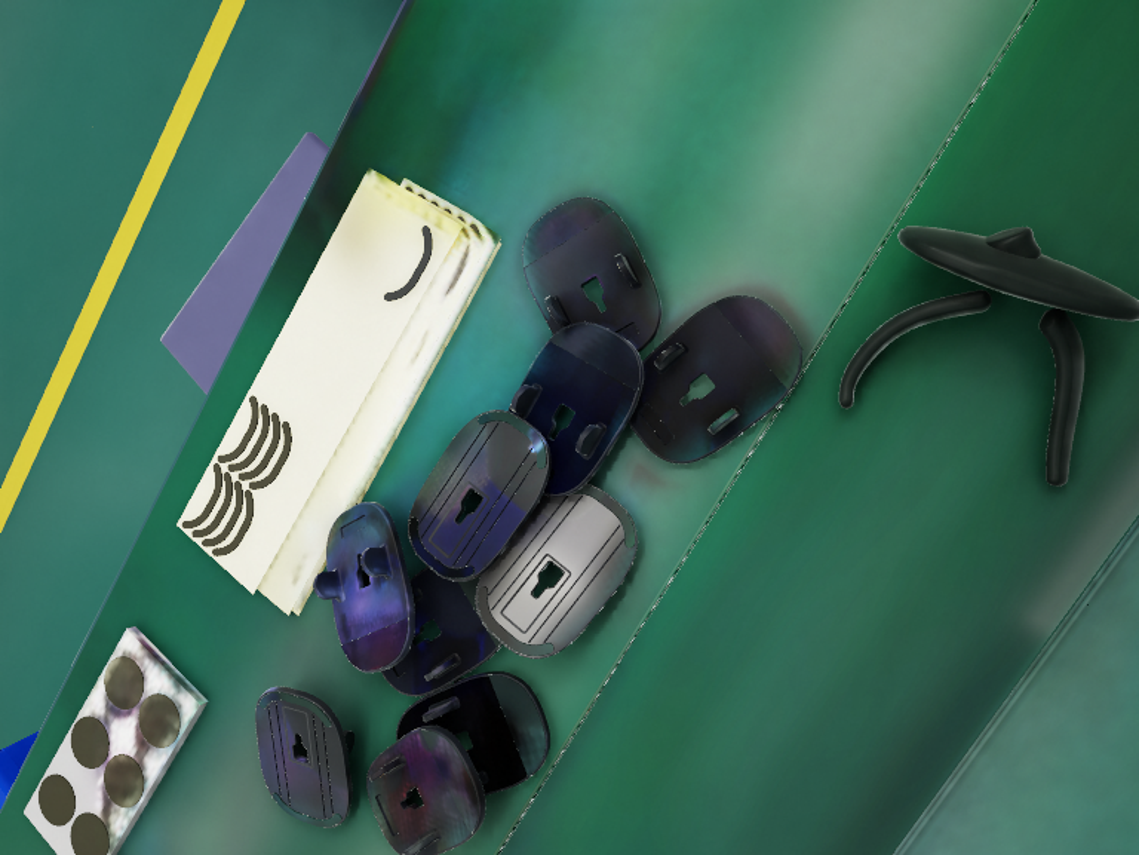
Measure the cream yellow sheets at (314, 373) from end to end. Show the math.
Real span ~ 35.5 cm
Edge pixels: (211, 556), (415, 197)
Span in pixels = sqrt((415 - 211)**2 + (556 - 197)**2) = 413 px
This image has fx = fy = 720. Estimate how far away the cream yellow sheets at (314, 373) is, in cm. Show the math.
Depth = focal length * real span / span in pixels = 720 * 35.5 / 413 = 61.9 cm
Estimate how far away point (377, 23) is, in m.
1.480
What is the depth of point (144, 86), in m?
1.675
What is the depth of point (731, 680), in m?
0.500
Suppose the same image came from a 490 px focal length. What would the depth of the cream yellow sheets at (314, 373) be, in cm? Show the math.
Depth = focal length * real span / span in pixels = 490 * 35.5 / 413 = 42.1 cm
